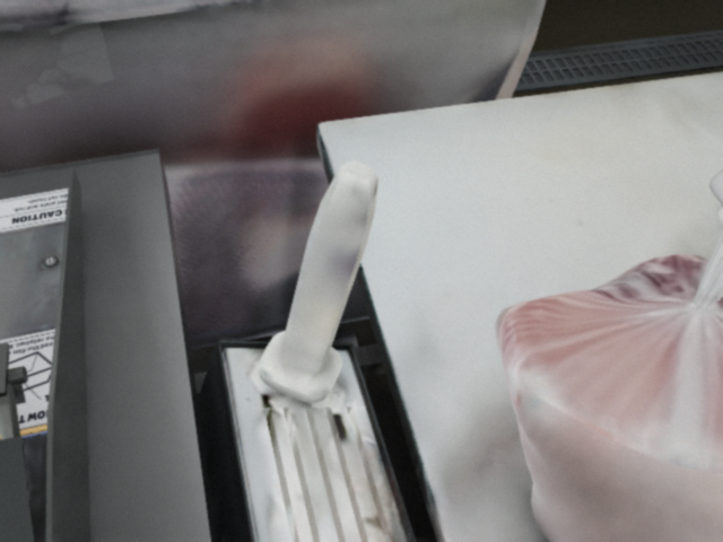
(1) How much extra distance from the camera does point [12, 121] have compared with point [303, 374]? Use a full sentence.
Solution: The extra depth of point [12, 121] over point [303, 374] is 20.2 centimeters.
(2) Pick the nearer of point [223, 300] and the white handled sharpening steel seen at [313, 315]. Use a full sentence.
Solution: Point [223, 300] and the white handled sharpening steel seen at [313, 315] differ in depth, and the closer of them is the white handled sharpening steel seen at [313, 315].
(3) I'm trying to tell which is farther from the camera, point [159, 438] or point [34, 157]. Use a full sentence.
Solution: Of point [159, 438] and point [34, 157], the one sitting further away is point [34, 157].
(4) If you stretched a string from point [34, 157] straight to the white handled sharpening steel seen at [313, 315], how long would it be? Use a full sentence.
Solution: Measured in 3D, the distance from point [34, 157] to the white handled sharpening steel seen at [313, 315] is 35.8 centimeters.
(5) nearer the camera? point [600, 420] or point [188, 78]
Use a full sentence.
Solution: Of the two, point [600, 420] and point [188, 78], the one nearest the camera is point [600, 420].
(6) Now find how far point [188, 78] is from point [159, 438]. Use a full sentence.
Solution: distance from point [159, 438] to point [188, 78] is roughly 30.8 centimeters
